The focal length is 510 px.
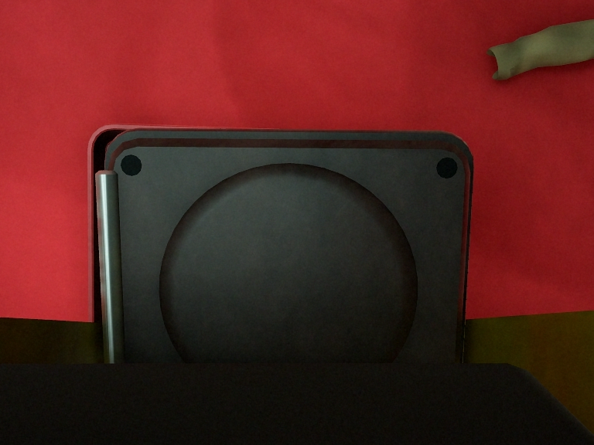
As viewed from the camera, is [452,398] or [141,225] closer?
[452,398]

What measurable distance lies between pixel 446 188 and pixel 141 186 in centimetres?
5.4

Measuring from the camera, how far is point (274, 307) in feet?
0.298

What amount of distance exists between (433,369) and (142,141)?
3.08 inches

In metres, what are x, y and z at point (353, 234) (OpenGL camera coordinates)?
(0.010, -0.002, -0.089)

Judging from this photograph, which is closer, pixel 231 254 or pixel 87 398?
pixel 87 398

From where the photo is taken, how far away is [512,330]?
0.080 metres

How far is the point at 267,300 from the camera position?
0.091m

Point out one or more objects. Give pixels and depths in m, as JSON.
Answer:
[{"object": "lumpy beige rod", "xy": [542, 44], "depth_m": 0.130}]

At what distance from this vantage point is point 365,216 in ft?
0.292

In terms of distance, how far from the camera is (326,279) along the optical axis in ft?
0.296

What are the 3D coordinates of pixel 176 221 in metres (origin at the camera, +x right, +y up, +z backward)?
(-0.022, 0.000, -0.091)

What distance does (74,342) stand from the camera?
0.285 feet

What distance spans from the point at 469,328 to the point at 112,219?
69 millimetres

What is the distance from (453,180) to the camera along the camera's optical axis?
90 mm

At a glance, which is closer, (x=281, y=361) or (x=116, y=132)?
(x=281, y=361)

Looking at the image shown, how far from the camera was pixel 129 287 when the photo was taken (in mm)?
93
